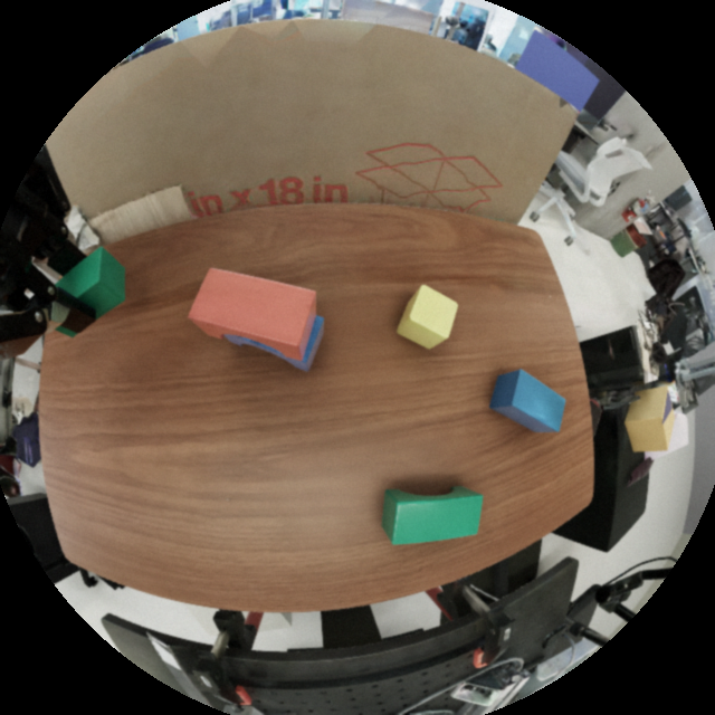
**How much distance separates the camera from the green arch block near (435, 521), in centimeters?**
Approximately 13.1 cm.

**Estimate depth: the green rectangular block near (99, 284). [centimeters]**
I'd say 9.0 cm.

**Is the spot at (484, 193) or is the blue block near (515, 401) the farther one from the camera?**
That would be the spot at (484, 193).

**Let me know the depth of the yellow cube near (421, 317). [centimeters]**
It's roughly 15.8 cm from the lens.

